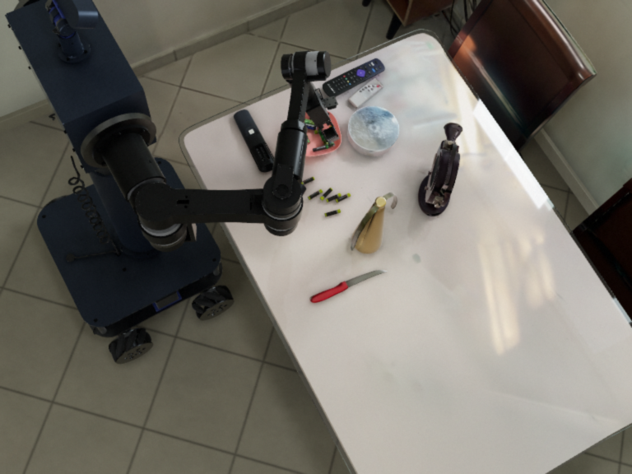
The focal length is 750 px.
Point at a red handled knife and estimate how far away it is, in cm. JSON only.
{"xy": [327, 292], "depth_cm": 191.9}
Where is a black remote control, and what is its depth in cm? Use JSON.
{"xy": [257, 146], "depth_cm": 204.6}
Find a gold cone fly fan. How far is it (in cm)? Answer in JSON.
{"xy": [365, 238], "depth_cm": 190.0}
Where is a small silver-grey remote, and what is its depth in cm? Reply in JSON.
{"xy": [360, 98], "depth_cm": 213.0}
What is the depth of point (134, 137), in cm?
158.6
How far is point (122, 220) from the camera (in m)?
2.246
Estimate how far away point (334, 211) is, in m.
2.002
